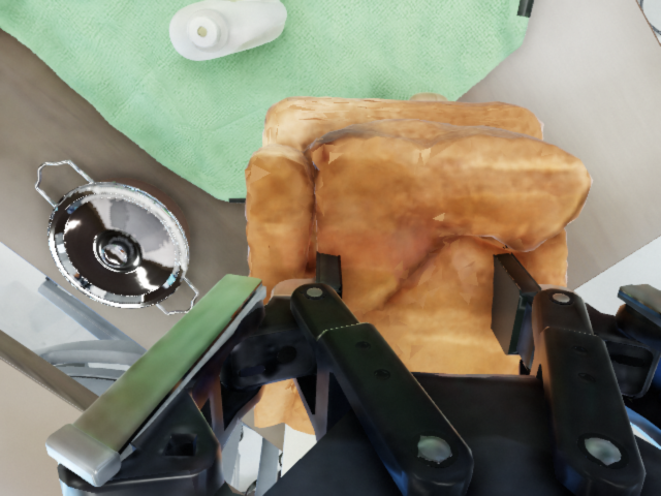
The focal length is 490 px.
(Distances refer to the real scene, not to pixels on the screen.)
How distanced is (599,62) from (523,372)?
10.81 inches

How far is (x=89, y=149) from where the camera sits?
13.72 inches

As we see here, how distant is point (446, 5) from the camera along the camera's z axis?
0.30 metres

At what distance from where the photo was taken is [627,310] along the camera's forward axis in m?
0.12

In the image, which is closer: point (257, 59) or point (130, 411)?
point (130, 411)

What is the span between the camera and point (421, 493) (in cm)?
6.9

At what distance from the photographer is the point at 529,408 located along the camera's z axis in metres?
0.09

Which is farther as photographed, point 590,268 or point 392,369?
point 590,268

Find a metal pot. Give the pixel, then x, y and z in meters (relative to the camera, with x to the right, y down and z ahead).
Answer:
(179,216), at (-0.111, -0.023, 0.357)

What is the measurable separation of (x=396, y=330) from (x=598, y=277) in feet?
4.10

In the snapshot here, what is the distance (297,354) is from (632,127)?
0.33 meters

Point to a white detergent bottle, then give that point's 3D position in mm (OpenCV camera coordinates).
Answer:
[218,20], at (-52, -106, 228)

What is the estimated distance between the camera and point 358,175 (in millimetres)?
144

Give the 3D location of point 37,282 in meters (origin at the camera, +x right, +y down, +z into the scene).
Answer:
(-0.734, 0.087, 1.222)

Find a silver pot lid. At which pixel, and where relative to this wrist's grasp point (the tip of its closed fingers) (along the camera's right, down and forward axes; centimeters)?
[88,236], offset (-19.8, -1.2, 17.3)

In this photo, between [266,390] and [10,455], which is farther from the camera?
[10,455]

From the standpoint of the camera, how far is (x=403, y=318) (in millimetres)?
151

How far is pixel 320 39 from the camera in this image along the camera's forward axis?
312 millimetres

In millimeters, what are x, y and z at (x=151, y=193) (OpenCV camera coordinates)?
(-127, -38, 345)

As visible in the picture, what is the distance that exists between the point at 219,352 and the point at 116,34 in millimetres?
288
